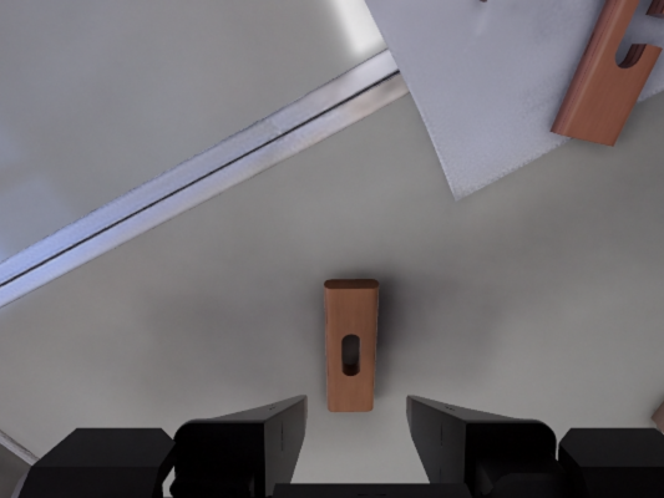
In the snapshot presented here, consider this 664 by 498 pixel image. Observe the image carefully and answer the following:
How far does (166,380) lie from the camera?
9.80 inches

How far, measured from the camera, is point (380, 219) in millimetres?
201

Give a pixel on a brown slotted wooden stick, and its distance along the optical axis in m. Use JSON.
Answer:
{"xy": [349, 314], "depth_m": 0.214}

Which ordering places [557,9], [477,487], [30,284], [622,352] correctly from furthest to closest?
[622,352] > [30,284] > [557,9] > [477,487]

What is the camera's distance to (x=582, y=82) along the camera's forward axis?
0.162m

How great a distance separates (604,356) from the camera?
24.0 centimetres

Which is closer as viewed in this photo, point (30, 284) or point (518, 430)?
point (518, 430)

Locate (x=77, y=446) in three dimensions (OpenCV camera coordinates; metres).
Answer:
(-0.071, 0.055, 0.115)

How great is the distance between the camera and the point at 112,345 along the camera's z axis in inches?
9.32

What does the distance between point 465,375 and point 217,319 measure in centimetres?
15.3

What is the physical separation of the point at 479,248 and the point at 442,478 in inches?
4.33

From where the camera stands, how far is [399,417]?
26.4cm

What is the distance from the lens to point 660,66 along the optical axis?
16.6 cm

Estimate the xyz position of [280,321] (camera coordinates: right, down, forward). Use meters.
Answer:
(-0.029, 0.041, 0.229)

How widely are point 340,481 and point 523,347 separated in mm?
164

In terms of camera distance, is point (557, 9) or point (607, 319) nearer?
point (557, 9)

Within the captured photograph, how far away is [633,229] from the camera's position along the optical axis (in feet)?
0.664

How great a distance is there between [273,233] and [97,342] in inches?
4.96
